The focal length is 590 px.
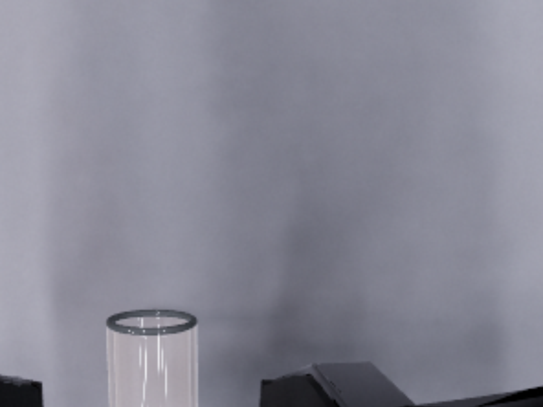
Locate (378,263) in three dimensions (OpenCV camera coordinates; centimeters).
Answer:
(2.0, 1.1, 10.9)

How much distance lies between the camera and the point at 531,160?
113 millimetres

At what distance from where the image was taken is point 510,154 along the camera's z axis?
0.11m

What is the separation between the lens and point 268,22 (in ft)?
0.34

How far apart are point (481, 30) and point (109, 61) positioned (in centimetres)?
7.3

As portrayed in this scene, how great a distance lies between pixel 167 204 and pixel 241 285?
0.02 meters

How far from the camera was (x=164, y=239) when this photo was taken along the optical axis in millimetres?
104

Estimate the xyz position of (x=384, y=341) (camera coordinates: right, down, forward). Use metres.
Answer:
(0.022, 0.026, 0.110)

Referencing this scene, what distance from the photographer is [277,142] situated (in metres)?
0.11

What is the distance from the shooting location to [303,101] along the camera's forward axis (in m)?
0.11

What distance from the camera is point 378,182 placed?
10.9cm

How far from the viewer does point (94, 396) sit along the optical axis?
103 mm

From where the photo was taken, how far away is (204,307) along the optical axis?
10.5 centimetres

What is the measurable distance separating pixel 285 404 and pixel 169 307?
0.04 m

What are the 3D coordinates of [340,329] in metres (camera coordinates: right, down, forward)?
(0.013, 0.023, 0.108)
